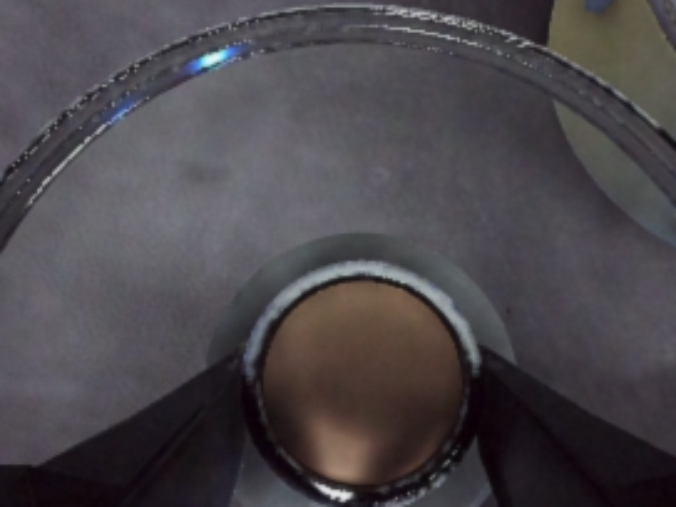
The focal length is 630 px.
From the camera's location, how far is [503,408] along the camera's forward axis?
11.1cm

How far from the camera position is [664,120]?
0.272m

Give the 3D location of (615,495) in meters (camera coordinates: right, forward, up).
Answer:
(0.033, 0.074, -0.028)

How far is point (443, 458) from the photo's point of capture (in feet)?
0.368

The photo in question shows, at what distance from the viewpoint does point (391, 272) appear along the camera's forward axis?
121 millimetres

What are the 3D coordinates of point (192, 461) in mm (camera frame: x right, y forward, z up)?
(-21, 95, -31)

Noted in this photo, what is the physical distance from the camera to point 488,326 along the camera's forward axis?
5.68 inches

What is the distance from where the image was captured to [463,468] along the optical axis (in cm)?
13.6

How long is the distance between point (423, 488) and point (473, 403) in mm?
17

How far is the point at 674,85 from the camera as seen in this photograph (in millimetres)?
257

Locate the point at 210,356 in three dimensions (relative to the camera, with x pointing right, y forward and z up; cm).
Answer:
(-2.9, 14.5, -2.3)

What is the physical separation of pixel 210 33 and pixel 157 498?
0.149m

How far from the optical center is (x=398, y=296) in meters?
0.120

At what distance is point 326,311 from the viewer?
4.67 inches
